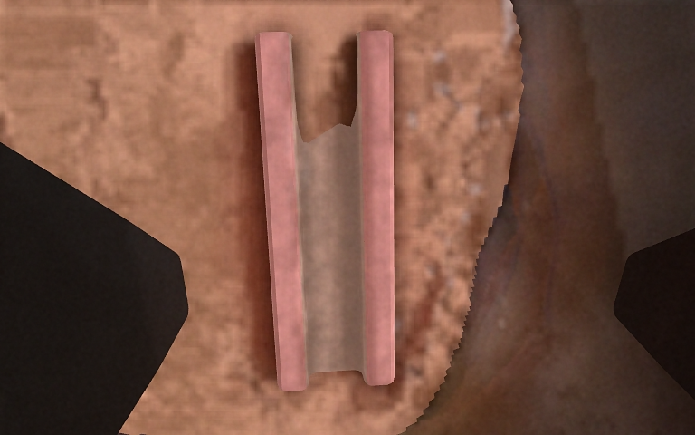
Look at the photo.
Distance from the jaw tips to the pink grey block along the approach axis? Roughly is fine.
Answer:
In the pointing direction, the distance still to close between the jaws and the pink grey block is 10 cm.
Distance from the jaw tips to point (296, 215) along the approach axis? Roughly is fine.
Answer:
In the pointing direction, the distance still to close between the jaws and point (296, 215) is 8 cm.
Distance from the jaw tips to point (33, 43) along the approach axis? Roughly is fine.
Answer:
In the pointing direction, the distance still to close between the jaws and point (33, 43) is 9 cm.
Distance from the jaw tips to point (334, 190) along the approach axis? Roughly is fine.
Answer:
In the pointing direction, the distance still to close between the jaws and point (334, 190) is 9 cm.
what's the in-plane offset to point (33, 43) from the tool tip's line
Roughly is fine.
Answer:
The alignment correction needed for point (33, 43) in the gripper's own frame is 11 cm to the left and 3 cm up.
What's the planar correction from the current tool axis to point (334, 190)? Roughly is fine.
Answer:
The alignment correction needed for point (334, 190) in the gripper frame is 1 cm to the left and 2 cm down.
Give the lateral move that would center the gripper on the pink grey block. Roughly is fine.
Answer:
The side offset from the fingertips to the pink grey block works out to 1 cm to the left.
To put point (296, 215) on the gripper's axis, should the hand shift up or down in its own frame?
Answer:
To aim directly at point (296, 215), the end effector must shift, in its own frame, down.
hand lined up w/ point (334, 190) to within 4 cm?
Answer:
Yes
